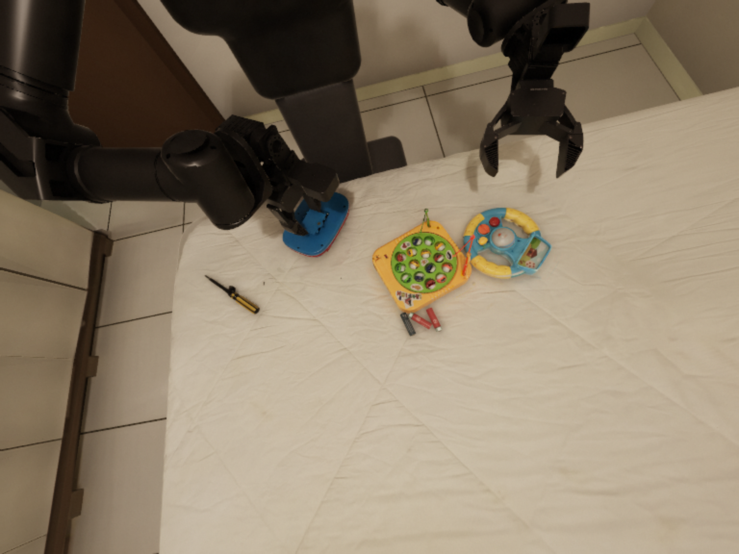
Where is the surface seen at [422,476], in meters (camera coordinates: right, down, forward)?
(0.096, 0.360, 0.533)

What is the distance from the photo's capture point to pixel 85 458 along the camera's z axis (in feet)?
4.197

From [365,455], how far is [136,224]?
5.877 ft

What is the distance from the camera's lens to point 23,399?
3.772 feet

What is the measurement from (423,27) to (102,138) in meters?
1.782

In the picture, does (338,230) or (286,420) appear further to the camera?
(338,230)

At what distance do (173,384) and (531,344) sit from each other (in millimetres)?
762

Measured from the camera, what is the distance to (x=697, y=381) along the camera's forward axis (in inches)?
20.26

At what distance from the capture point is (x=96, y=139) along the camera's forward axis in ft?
1.548

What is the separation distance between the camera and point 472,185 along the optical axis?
2.304ft

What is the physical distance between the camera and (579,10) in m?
0.362

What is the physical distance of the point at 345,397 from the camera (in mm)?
593

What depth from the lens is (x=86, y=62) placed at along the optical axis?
4.161 ft

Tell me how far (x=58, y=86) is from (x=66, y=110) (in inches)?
1.51

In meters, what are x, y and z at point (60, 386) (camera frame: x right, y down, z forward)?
(-1.337, 0.472, 1.277)

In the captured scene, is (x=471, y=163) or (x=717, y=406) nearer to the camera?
(x=717, y=406)

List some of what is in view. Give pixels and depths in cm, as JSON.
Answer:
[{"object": "yellow fishing game", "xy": [407, 295], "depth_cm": 60.7}]

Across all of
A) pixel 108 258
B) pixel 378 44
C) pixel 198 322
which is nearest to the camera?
pixel 198 322
